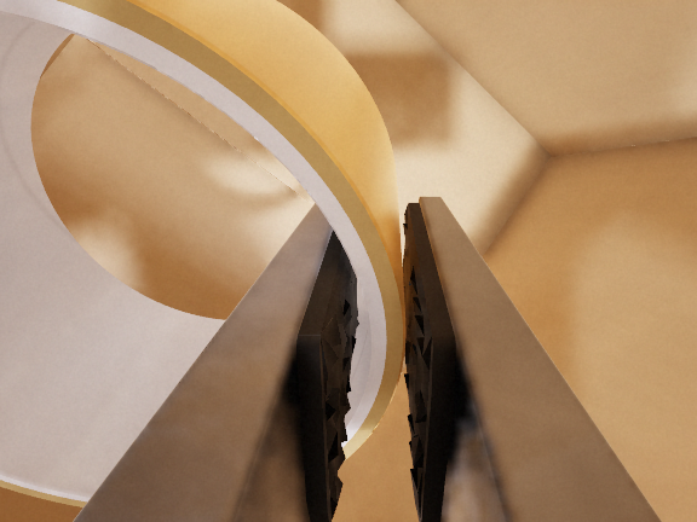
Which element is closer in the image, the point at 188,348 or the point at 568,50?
the point at 188,348

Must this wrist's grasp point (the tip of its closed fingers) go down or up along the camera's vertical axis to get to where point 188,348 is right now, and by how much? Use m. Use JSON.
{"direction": "down", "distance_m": 0.022}

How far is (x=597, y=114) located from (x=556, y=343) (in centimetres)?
11.6

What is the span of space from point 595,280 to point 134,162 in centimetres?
22.0

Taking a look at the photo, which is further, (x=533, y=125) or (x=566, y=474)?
(x=533, y=125)

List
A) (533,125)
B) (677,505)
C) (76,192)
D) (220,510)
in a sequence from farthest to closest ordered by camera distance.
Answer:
(533,125), (76,192), (677,505), (220,510)

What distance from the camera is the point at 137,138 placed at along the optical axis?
0.717 ft

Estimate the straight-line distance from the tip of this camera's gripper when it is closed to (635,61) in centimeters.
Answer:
15.6

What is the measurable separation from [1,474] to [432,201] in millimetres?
87

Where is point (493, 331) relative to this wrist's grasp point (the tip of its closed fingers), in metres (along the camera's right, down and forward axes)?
(0.006, 0.006, -0.045)

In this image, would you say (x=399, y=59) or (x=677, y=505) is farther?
(x=399, y=59)

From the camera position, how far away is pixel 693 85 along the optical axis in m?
0.15

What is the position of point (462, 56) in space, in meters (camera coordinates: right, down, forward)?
(0.063, -0.113, 0.234)

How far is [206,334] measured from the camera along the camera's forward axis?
0.12 meters

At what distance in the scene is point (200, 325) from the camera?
12.2 centimetres

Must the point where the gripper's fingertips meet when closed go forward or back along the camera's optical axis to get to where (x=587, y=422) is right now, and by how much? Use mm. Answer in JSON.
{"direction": "back", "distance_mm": 55}

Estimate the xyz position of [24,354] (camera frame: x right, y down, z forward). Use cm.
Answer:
(-6.4, 1.9, 9.3)

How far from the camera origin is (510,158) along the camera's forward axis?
258 millimetres

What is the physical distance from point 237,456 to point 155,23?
0.04m

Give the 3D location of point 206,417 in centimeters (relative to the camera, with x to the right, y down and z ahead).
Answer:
(-0.9, 1.0, 2.8)

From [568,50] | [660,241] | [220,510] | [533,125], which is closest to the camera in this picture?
[220,510]

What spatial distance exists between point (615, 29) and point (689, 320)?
11.1 cm

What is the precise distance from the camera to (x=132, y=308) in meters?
0.12

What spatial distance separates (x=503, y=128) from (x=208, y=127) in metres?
0.17

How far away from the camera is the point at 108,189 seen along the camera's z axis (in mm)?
219

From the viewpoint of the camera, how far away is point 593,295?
172mm

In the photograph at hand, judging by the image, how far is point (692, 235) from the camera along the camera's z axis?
0.487ft
